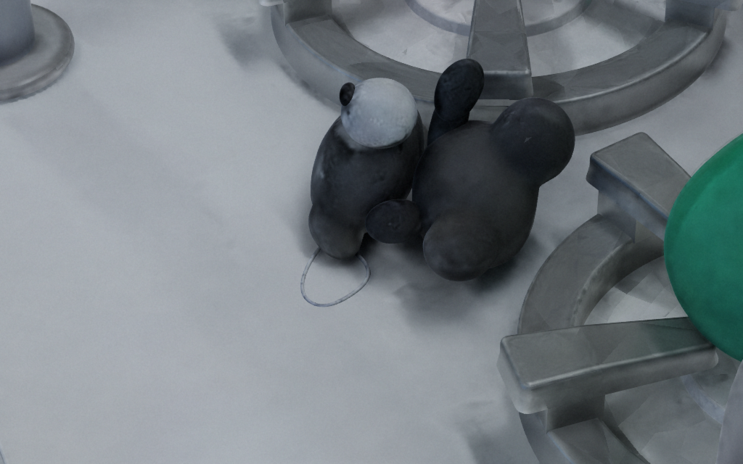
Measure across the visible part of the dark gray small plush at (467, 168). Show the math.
Real span ~ 6.7 cm
Edge pixels: (311, 198), (573, 149)
Span in pixels = sqrt((573 - 311)**2 + (198 - 149)**2) = 267 px
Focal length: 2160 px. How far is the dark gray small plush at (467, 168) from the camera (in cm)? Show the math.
Distance = focal length * real span / span in pixels = 2160 * 6.7 / 267 = 54.2 cm
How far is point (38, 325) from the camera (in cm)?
52.5
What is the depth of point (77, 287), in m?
0.535
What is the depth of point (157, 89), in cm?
59.7
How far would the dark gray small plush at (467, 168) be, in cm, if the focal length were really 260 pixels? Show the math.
Distance = focal length * real span / span in pixels = 260 * 6.7 / 267 = 6.5 cm
